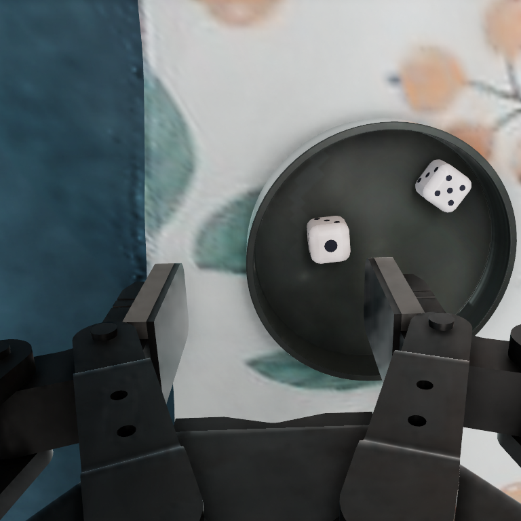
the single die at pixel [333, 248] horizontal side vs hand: Right.
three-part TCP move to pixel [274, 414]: 0.1cm to the left; 6.2cm down; 3.4cm forward.
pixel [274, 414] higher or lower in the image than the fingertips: Lower.
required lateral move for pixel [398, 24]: Right.
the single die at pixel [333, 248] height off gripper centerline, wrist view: 0.7cm up.
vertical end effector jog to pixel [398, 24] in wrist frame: 6.9cm up.
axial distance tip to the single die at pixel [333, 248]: 1.9cm.
